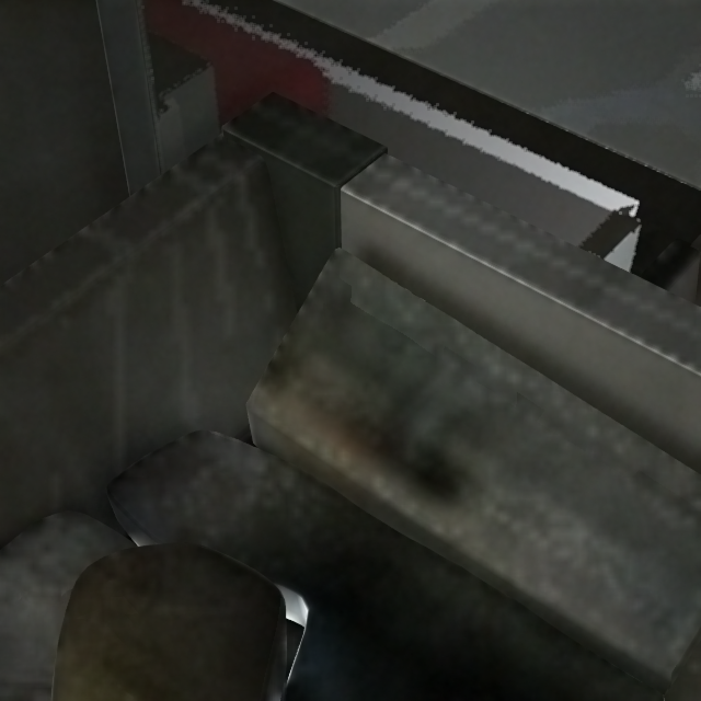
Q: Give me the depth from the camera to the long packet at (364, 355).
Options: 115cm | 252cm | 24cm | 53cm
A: 24cm
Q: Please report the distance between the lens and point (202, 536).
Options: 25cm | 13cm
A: 25cm
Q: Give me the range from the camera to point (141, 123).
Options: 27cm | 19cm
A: 27cm
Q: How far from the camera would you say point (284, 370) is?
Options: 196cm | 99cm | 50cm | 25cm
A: 25cm
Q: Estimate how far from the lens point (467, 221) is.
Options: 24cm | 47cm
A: 24cm
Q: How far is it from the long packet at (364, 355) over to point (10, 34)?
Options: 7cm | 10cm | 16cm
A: 10cm
